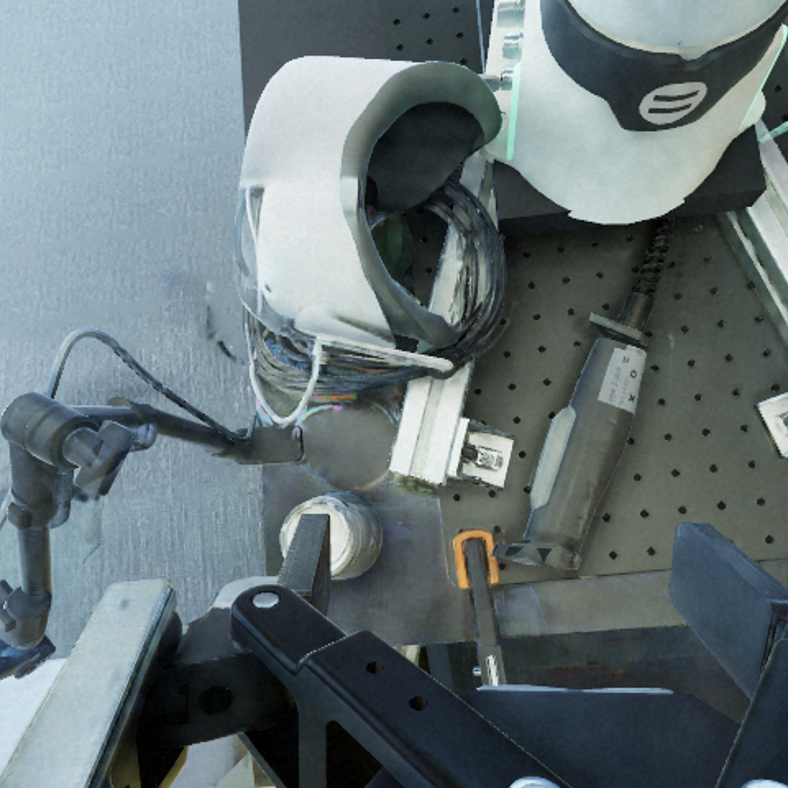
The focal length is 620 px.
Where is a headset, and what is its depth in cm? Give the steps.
Pixel: (337, 178)
Opposite edges: (332, 346), (388, 60)
Span in pixels = sqrt((388 - 332)^2 + (346 - 60)^2) = 291 px
True span: about 17.3 cm
Depth = focal length * true span / span in pixels = 620 * 17.3 / 291 = 36.9 cm
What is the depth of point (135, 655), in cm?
8.5
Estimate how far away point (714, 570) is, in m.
0.13
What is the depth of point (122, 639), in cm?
8.8
